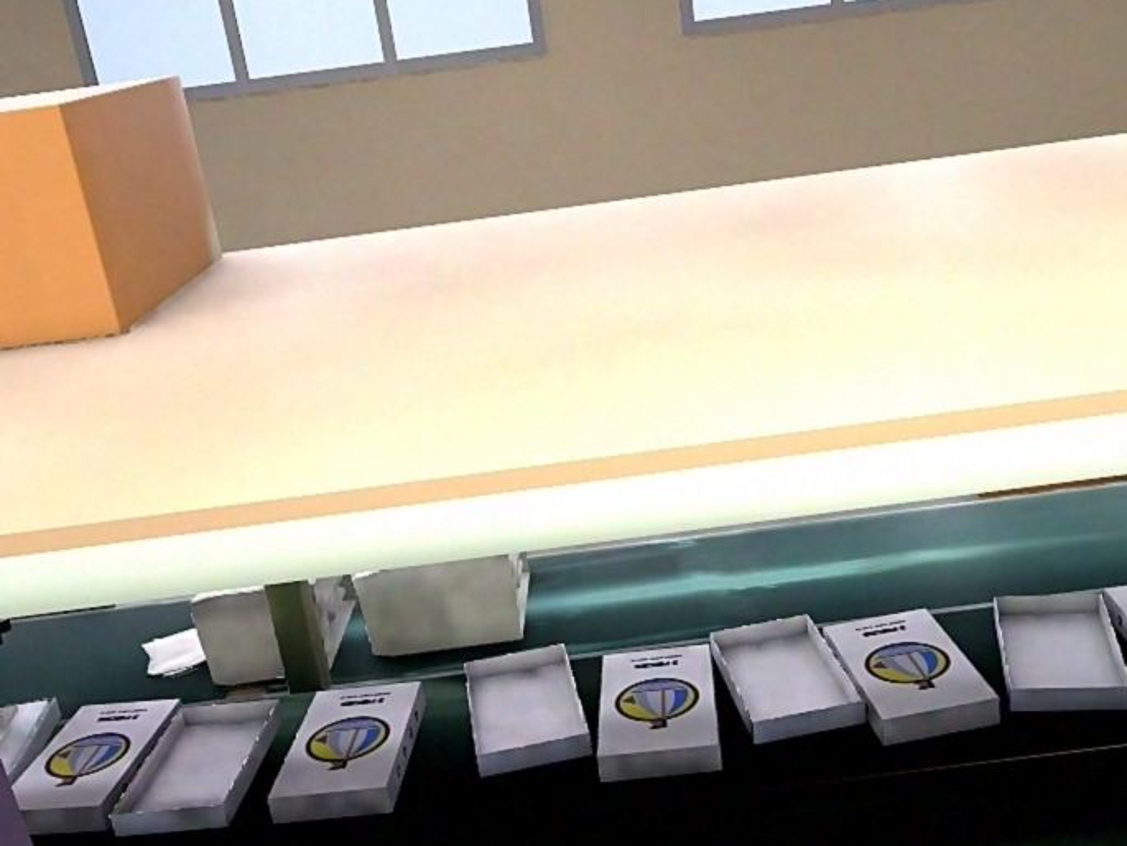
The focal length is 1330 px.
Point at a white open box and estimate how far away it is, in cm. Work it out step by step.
Pixel: (1058, 662)
Endpoints: (1000, 654), (1120, 650)
Size in the image = √((1120 - 1000)² + (654 - 650)²) = 120 px
True size ≈ 11.4 cm
Distance from the camera = focal length × true size / size in the image = 1330 × 11.4 / 120 = 126.3 cm
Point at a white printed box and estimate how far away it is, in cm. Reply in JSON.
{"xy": [371, 756], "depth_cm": 123.7}
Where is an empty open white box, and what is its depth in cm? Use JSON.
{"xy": [180, 771], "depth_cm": 130.5}
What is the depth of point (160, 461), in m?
0.689
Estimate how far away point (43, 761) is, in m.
1.305
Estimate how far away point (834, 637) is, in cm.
133.7
